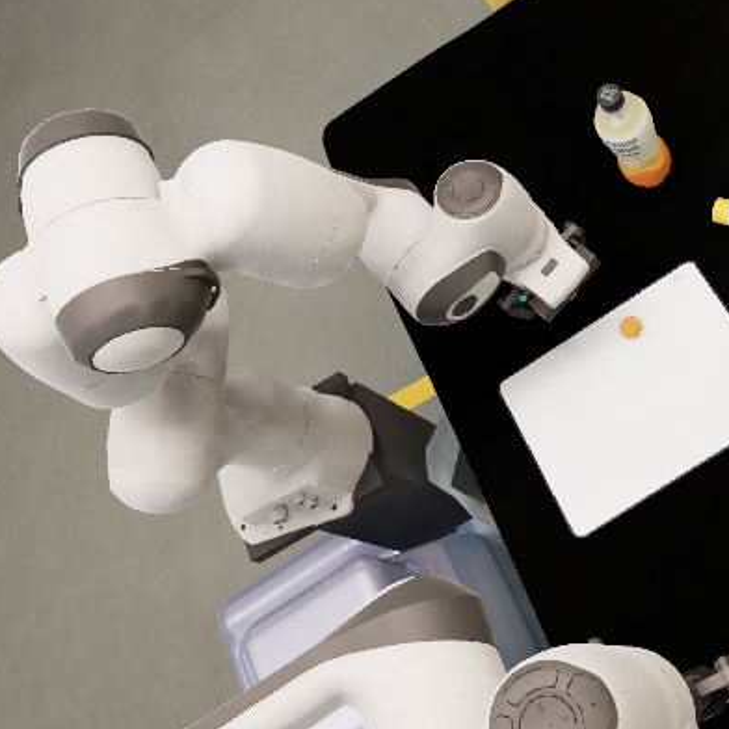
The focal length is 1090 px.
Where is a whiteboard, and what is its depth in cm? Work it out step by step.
Location: (597, 423)
Opposite edges: (589, 322), (686, 474)
Apparent size = √((686 − 589)² + (474 − 322)²) = 180 px
Real size ≈ 22.3 cm
Distance from the camera = focal length × real size / apparent size = 1090 × 22.3 / 180 = 135.0 cm
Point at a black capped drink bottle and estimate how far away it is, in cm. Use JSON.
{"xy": [644, 157], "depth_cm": 133.8}
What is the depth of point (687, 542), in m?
1.237
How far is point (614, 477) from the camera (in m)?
1.291
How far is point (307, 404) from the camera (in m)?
1.305
